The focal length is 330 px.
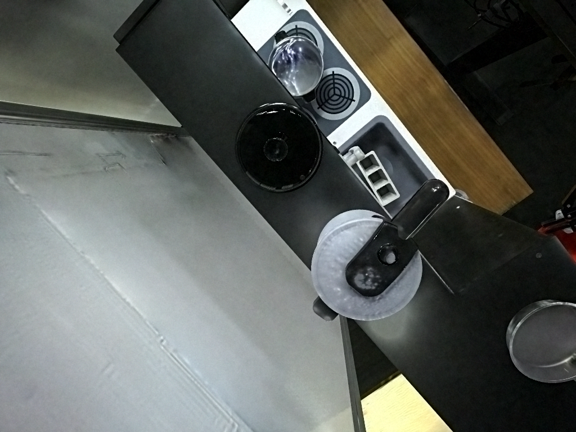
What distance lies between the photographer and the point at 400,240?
365 millimetres

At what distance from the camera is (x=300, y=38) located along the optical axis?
70.8 centimetres

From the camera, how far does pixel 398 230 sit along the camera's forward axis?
36.6 cm

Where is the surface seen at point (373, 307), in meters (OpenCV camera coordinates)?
(0.103, 0.111, 0.395)

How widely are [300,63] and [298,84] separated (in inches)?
1.75

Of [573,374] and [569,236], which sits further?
[569,236]

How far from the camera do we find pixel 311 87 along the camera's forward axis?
0.776 metres

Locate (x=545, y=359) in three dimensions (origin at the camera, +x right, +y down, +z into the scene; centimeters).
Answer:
(37.6, 21.0, 48.0)

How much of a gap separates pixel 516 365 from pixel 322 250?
1.096 feet

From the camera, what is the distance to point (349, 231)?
0.380 metres

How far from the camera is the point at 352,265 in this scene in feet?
1.219

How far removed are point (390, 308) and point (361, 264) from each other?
0.244 feet

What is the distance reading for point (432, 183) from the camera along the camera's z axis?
357mm

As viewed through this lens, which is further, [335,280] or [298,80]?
[298,80]

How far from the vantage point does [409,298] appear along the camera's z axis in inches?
15.39

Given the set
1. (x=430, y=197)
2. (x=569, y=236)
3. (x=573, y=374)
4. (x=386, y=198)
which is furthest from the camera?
(x=386, y=198)

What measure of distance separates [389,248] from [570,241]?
544 mm
